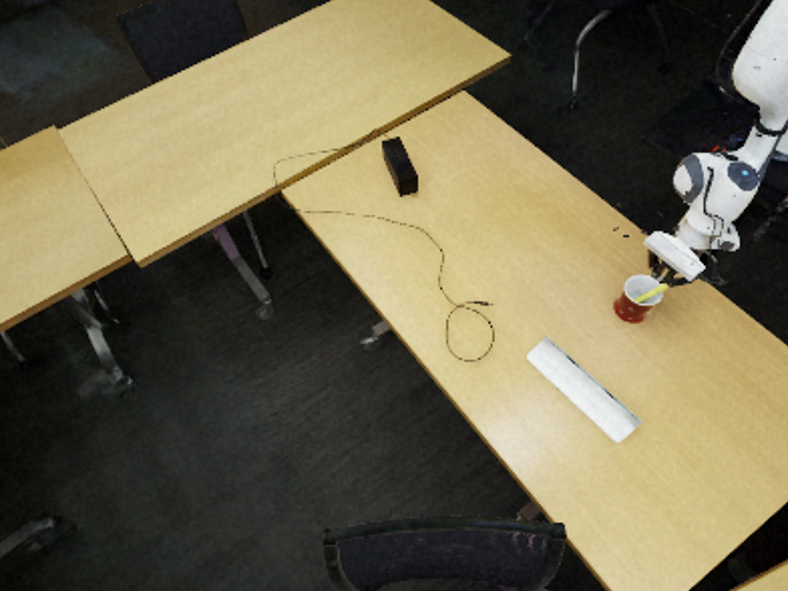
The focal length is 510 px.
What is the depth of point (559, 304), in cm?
138.2
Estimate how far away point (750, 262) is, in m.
2.247
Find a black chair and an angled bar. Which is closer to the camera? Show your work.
Black chair: pixel (171, 37), depth ≈ 195.0 cm
Angled bar: pixel (551, 366), depth ≈ 129.0 cm
Depths: 129.0 < 195.0
Answer: angled bar
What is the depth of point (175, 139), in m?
1.791
